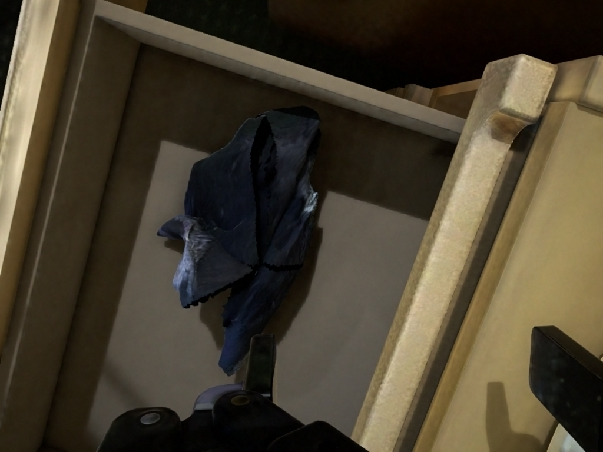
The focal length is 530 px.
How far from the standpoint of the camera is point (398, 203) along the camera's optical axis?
1.273 feet

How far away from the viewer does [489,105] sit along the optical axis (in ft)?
0.768

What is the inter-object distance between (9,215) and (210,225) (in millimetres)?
118

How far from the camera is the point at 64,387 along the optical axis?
40.4 cm

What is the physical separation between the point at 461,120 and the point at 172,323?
25.2 cm

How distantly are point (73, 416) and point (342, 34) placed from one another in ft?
1.795

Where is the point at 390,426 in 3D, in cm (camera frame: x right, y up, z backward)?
(4.5, -10.2, -26.7)

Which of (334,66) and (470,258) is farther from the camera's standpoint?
(334,66)

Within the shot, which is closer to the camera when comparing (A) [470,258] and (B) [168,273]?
(A) [470,258]

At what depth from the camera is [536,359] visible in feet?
0.523

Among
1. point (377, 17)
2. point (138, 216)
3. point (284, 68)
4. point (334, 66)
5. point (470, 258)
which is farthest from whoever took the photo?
point (334, 66)

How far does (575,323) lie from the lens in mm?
224

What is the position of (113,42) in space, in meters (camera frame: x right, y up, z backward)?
(-0.109, 0.107, -0.307)

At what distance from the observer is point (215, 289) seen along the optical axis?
321mm

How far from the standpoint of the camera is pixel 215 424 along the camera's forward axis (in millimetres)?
112

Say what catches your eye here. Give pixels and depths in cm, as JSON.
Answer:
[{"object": "crumpled dark cloth", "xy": [255, 178], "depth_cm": 31.9}]

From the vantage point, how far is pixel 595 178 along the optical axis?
0.211 m

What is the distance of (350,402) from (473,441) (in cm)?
19.3
